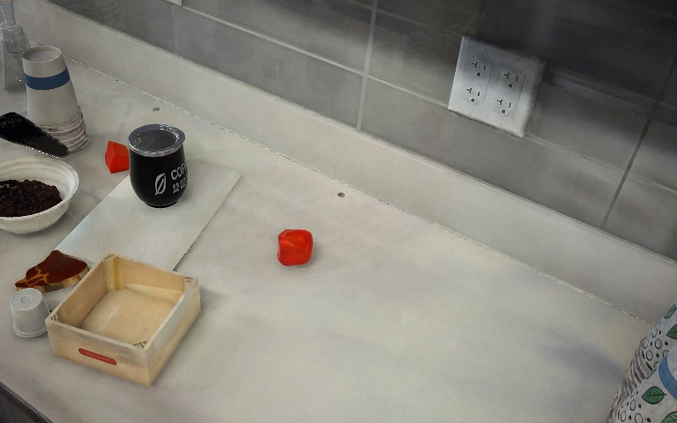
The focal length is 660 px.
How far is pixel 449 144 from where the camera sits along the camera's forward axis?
3.311 ft

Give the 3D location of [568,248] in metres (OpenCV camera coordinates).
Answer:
(0.340, 0.054, 0.976)

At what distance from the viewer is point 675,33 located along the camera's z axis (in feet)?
2.497

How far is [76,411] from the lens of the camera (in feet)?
2.508

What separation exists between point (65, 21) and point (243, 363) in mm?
911

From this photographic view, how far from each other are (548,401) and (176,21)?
88.9 cm

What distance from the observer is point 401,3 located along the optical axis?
0.934 metres

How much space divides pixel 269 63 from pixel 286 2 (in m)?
0.122

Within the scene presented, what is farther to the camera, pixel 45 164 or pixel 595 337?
pixel 45 164

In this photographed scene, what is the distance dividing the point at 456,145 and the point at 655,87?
0.959 ft

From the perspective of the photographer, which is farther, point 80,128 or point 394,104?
point 80,128

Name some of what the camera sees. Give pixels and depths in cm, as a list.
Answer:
- small cup (33, 319): 82.3 cm
- black tumbler (170, 168): 100.1 cm
- tumbler lid (155, 136): 101.7 cm
- white bowl (46, 173): 104.3 cm
- light wooden box (103, 333): 84.9 cm

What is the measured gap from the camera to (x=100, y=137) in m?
1.198

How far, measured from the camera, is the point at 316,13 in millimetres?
1024

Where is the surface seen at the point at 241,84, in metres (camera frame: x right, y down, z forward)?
(-0.172, -0.228, 1.180)

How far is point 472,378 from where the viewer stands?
85.1 centimetres

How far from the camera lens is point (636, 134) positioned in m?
0.845

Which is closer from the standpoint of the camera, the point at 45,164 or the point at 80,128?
the point at 45,164
